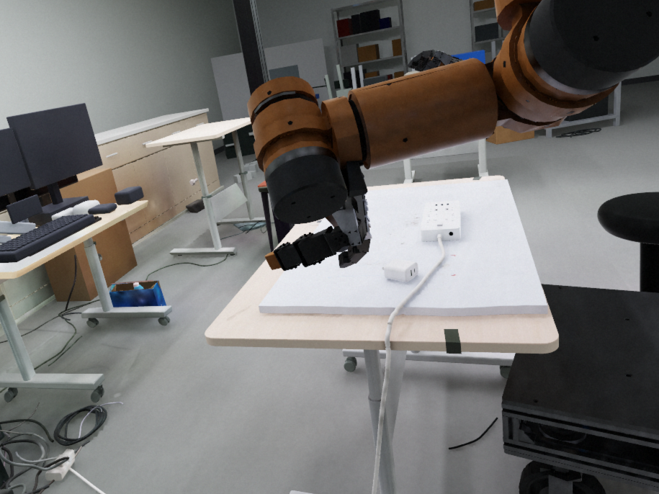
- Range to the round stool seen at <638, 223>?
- 1.45 metres
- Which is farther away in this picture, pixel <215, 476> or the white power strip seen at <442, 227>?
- Pixel <215, 476>
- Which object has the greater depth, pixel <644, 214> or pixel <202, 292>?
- Pixel <202, 292>
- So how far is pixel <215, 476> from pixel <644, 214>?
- 1.43 metres
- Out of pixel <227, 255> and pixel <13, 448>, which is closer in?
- Pixel <13, 448>
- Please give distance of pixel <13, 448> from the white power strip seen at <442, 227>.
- 1.64 metres
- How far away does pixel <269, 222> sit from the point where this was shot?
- 3.07 metres
